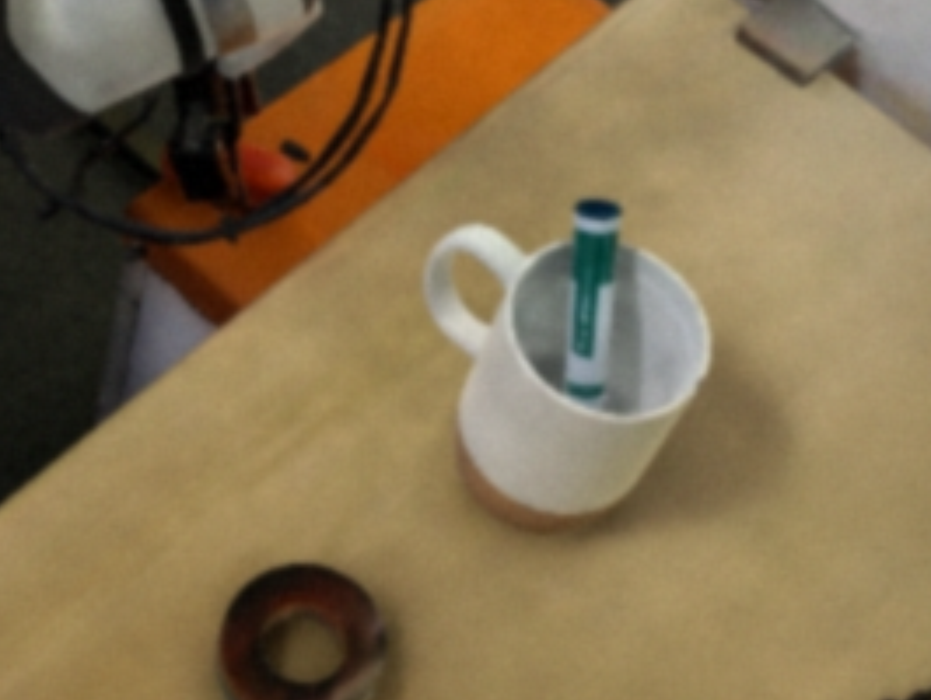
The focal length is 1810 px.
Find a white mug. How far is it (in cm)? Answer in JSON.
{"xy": [568, 481], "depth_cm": 74.6}
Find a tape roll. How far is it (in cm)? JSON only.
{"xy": [309, 600], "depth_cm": 72.6}
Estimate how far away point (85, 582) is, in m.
0.722
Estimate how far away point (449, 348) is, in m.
0.842
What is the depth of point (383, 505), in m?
0.782
